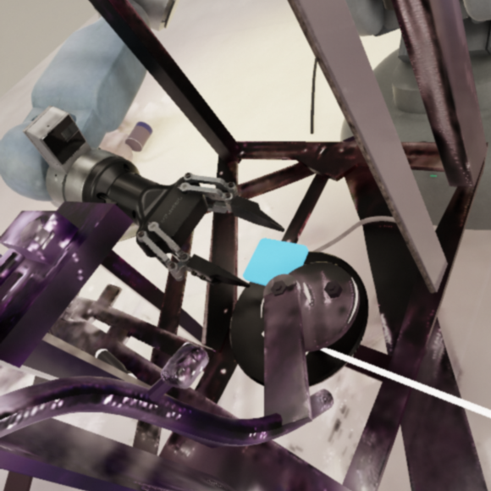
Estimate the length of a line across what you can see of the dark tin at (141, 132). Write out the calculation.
Physical size ~ 14.8 cm
Edges: (131, 148), (147, 123)
Size in pixels = sqrt((147 - 131)**2 + (148 - 123)**2) = 30 px
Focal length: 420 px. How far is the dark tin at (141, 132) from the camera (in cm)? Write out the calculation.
Distance from the camera = focal length * physical size / size in pixels = 420 * 14.8 / 30 = 207.2 cm
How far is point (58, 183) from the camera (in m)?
0.43
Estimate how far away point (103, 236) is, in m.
0.17
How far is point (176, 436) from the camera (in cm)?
38.9
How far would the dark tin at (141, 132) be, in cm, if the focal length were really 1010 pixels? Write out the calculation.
Distance from the camera = focal length * physical size / size in pixels = 1010 * 14.8 / 30 = 498.3 cm
